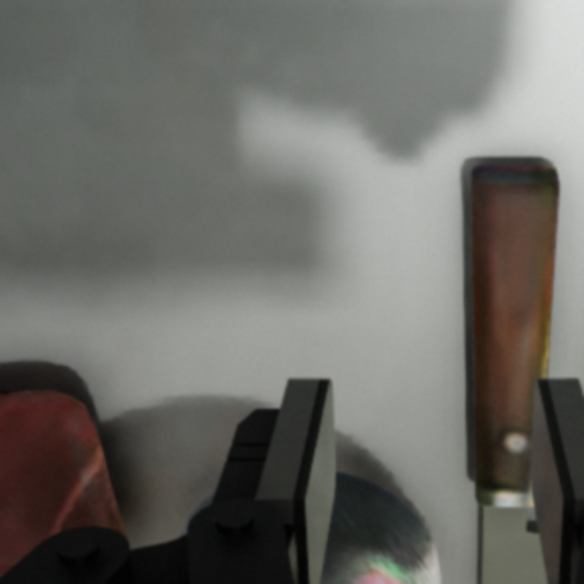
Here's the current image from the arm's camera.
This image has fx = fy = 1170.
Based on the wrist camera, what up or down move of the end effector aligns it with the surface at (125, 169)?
0.5 in up
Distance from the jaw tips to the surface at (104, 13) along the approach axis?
4.0 in
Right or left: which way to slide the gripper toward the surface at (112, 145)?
left
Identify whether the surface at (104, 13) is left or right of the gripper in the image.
left
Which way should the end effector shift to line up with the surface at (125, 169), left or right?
left
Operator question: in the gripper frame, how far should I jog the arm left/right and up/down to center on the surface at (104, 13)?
2.9 in left, 2.0 in up
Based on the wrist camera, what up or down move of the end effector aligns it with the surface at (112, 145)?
0.7 in up
